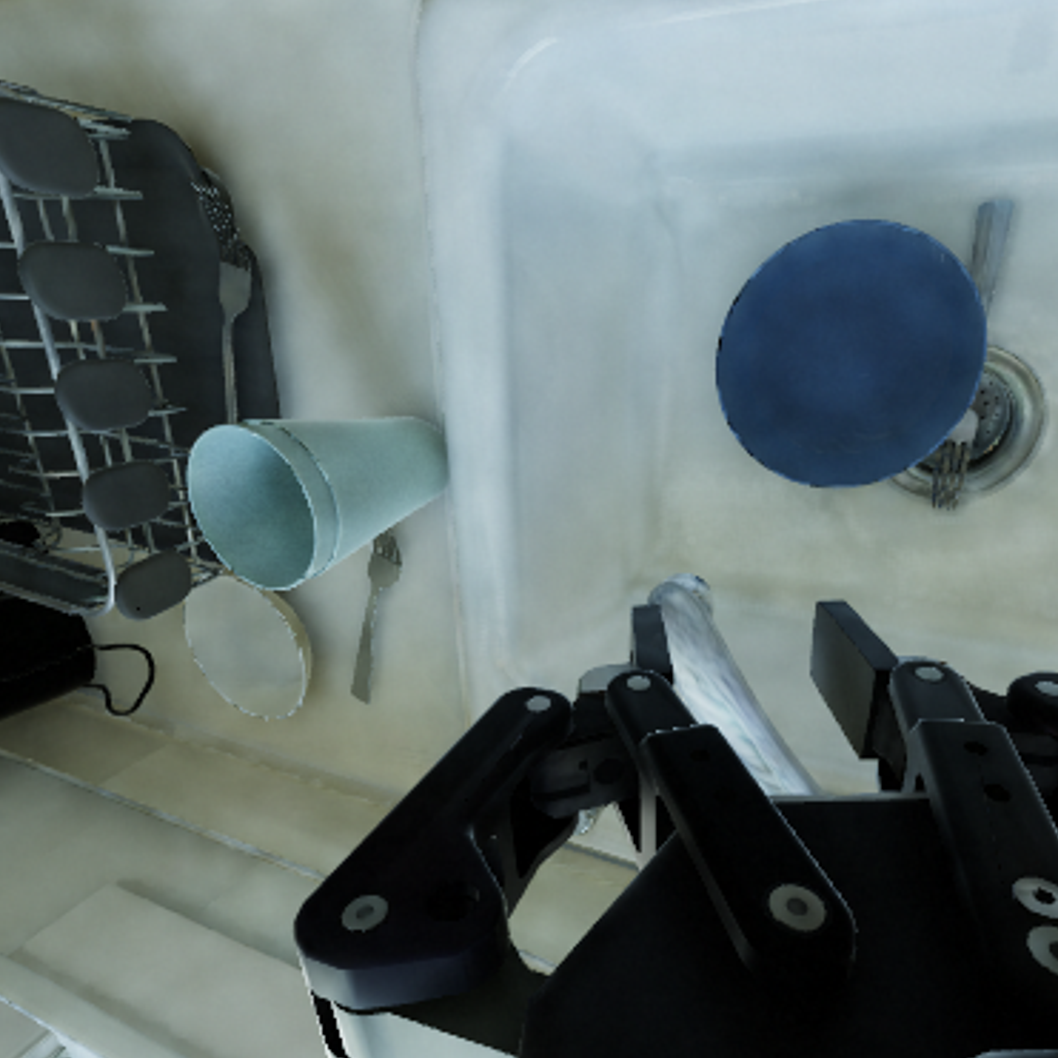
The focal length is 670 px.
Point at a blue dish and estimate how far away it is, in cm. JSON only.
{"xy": [831, 380], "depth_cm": 49.8}
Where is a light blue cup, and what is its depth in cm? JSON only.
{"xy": [286, 523], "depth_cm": 40.8}
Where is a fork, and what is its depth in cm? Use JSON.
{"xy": [229, 283], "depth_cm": 44.8}
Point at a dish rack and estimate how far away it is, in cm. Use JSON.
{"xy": [47, 278], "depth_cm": 35.1}
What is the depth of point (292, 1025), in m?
0.438
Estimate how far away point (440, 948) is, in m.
0.073
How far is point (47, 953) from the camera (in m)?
0.487
